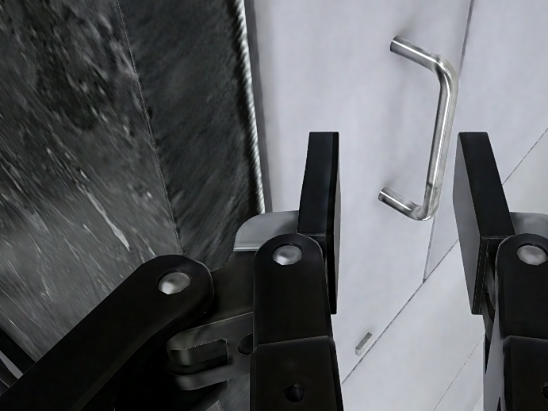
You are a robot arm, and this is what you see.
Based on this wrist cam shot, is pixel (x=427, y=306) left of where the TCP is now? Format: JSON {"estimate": false}
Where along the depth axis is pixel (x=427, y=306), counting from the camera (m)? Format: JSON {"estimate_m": 0.569}
